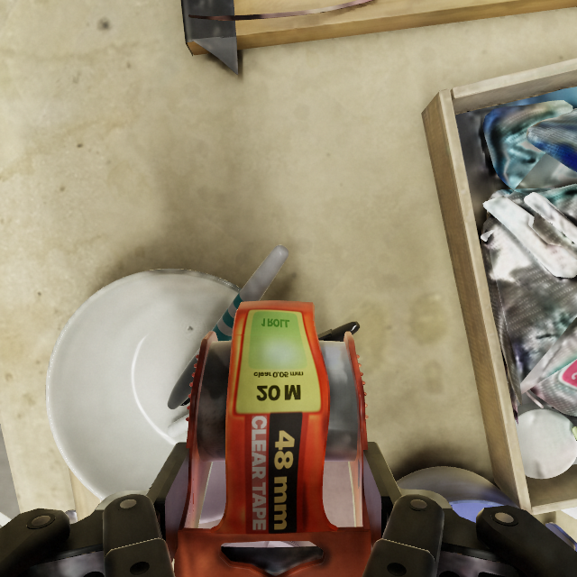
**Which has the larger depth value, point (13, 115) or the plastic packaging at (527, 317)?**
point (13, 115)

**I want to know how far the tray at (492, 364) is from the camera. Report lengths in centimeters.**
24.7

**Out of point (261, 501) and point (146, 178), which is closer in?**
point (261, 501)

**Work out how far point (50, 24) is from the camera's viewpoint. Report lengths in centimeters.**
27.6

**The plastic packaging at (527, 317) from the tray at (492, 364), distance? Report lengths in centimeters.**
3.2

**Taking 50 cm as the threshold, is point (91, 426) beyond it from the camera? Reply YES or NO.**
NO

